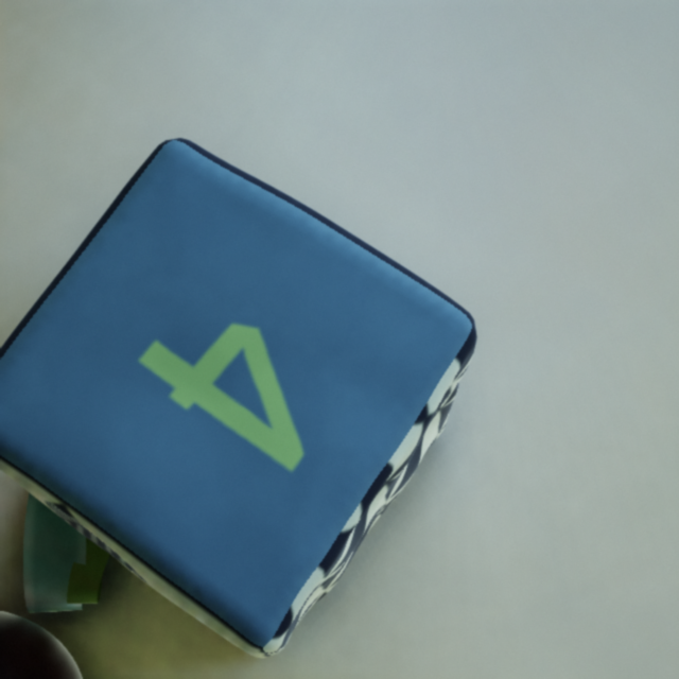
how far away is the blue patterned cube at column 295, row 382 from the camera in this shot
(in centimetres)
31.0 cm
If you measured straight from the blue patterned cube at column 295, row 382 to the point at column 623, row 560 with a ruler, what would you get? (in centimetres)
11.9 cm
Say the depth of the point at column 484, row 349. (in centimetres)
39.8 cm
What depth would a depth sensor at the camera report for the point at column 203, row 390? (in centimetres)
31.0 cm
